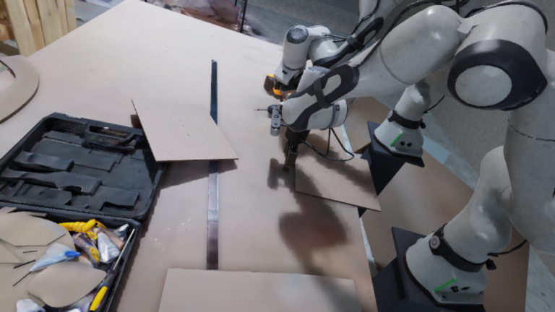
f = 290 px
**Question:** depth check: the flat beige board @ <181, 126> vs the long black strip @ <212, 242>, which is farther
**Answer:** The flat beige board

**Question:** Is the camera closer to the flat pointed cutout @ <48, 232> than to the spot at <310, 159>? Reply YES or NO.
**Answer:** YES

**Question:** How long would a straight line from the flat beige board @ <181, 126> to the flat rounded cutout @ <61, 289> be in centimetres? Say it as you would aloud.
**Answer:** Fifty-four centimetres

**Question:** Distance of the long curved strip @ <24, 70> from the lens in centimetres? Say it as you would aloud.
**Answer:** Ninety-six centimetres

